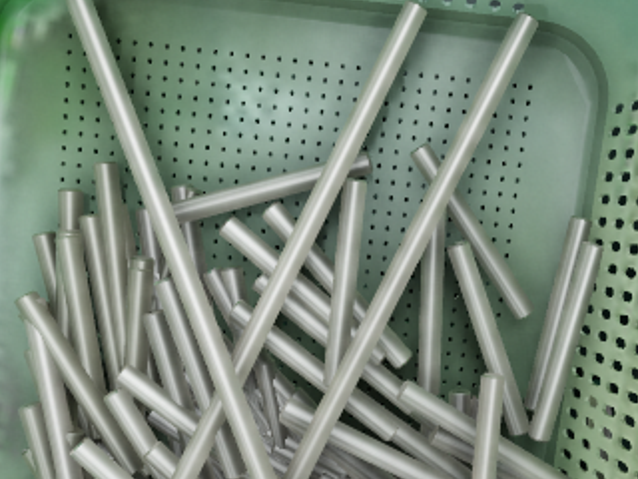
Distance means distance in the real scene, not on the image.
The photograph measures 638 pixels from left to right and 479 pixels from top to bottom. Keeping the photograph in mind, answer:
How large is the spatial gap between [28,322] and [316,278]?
0.244 ft

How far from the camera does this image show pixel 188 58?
23.2cm

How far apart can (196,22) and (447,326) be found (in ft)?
0.346

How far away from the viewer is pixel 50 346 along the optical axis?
0.746ft

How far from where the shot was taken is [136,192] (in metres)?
0.237

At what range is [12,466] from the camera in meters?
0.250

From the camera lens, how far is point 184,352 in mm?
218

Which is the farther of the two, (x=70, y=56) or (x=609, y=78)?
(x=70, y=56)

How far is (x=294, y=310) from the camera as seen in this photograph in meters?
0.225

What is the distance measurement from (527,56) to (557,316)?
7.0 centimetres

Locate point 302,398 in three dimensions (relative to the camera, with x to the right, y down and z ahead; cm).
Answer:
(-0.5, 4.4, 23.4)

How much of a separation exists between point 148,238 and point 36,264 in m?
0.034

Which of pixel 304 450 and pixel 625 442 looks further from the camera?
pixel 625 442

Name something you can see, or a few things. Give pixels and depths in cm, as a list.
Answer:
- silver rod (373, 100): 21.0 cm

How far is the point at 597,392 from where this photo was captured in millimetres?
210

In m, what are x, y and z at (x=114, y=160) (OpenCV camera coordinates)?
(-0.054, -0.021, 0.237)

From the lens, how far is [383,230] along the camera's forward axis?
23.1 centimetres
